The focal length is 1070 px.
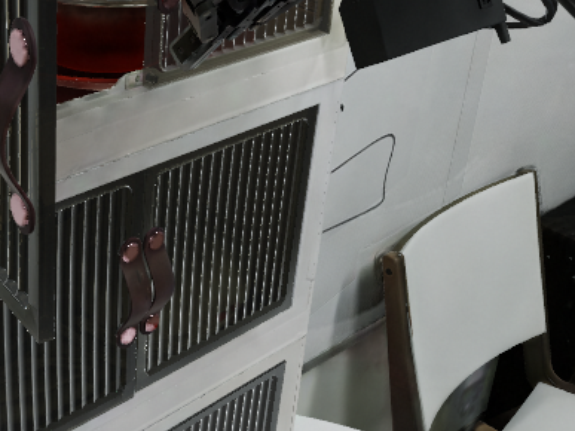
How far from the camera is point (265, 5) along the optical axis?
0.648m

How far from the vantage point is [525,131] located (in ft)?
6.503

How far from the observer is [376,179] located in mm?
1660

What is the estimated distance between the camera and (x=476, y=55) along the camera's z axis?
1.736 m

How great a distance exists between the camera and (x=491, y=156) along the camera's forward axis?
1.921m

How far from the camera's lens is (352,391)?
191.8cm

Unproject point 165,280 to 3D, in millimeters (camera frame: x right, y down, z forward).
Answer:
(-93, 49, 807)

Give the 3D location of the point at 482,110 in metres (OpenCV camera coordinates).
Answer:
(0.320, -0.175, 1.827)

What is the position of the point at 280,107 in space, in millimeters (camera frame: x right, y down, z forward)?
(-7, -86, 856)

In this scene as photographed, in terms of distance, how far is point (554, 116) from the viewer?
2.051m

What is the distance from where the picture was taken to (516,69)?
185.8cm

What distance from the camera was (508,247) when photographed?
76.79 inches

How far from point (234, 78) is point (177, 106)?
2.30 inches
